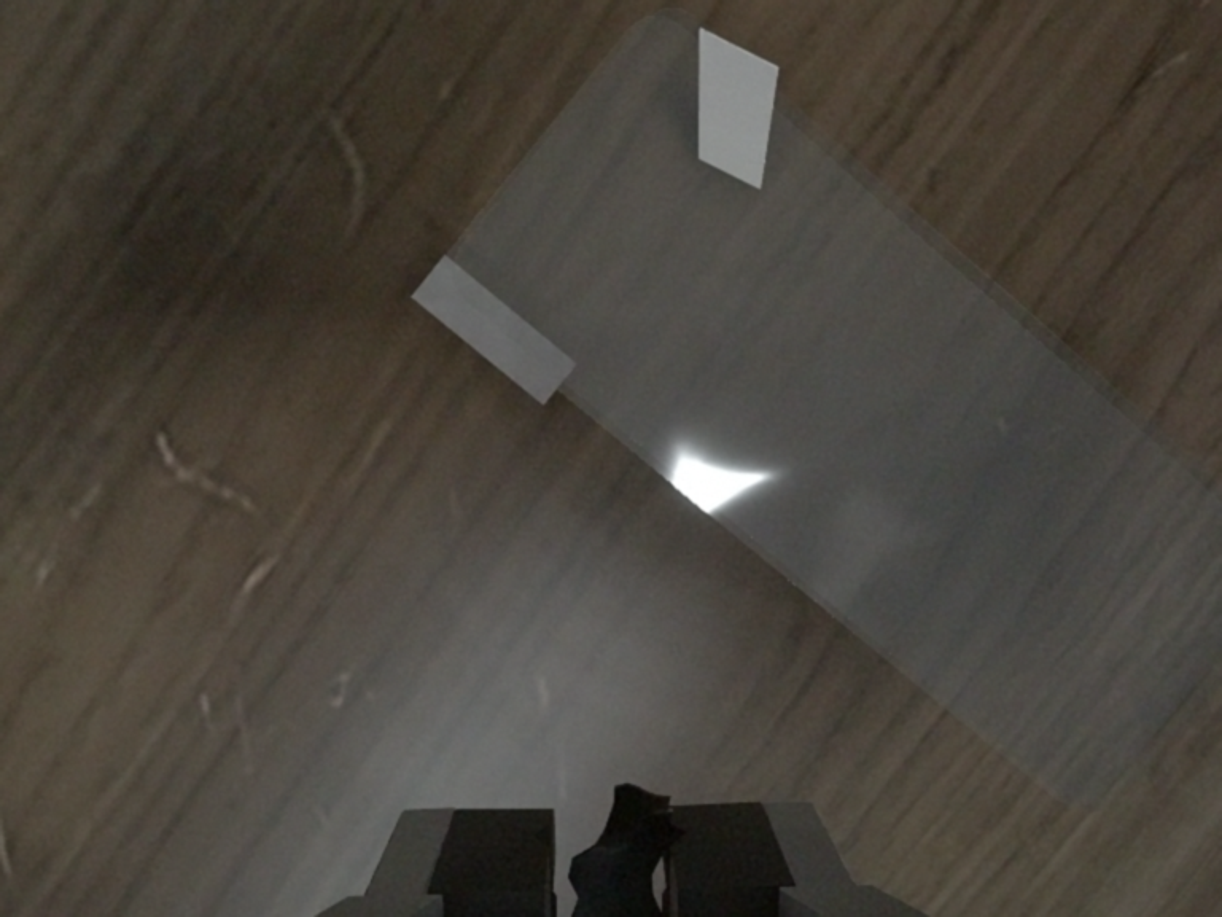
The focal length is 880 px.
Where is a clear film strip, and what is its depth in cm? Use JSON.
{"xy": [963, 481], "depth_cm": 15.3}
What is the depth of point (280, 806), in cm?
15.6
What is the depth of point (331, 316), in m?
0.15
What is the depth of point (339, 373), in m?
0.15
